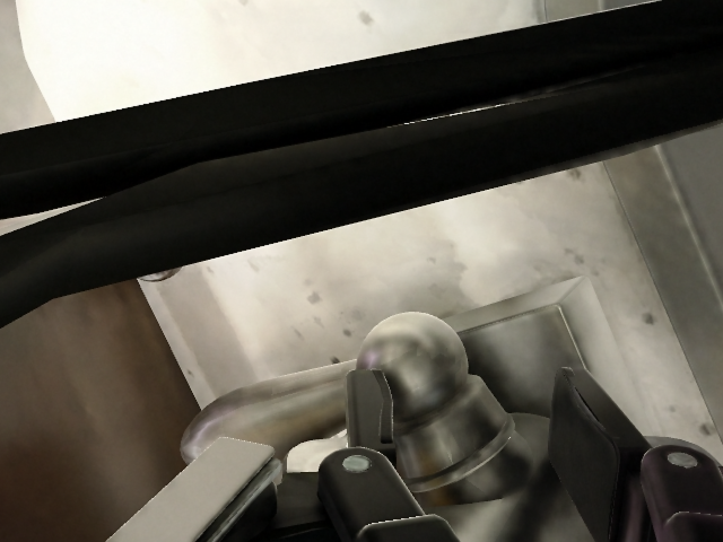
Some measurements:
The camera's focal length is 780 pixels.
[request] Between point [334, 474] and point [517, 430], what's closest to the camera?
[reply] point [334, 474]
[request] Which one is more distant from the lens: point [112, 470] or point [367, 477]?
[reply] point [112, 470]
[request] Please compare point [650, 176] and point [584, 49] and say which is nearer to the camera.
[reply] point [584, 49]
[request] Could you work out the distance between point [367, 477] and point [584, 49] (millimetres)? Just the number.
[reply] 86
